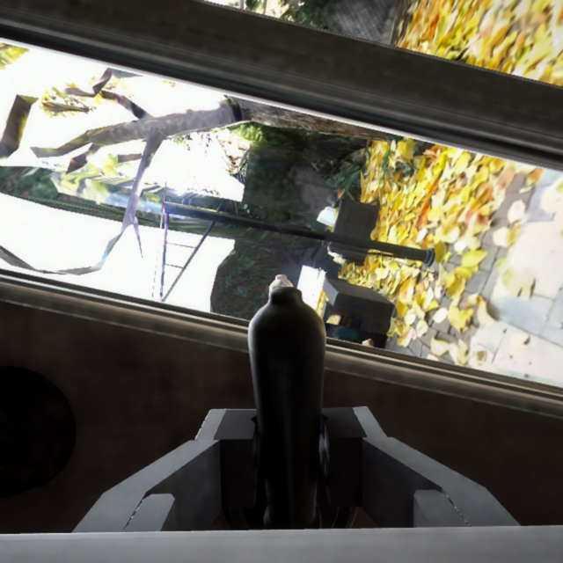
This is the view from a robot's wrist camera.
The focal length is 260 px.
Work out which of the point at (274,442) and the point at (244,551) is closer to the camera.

the point at (244,551)

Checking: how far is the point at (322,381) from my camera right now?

3in

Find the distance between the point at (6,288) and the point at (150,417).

4in

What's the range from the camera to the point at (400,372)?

5in

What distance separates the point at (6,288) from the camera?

5in

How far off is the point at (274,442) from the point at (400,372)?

4in

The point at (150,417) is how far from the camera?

5in

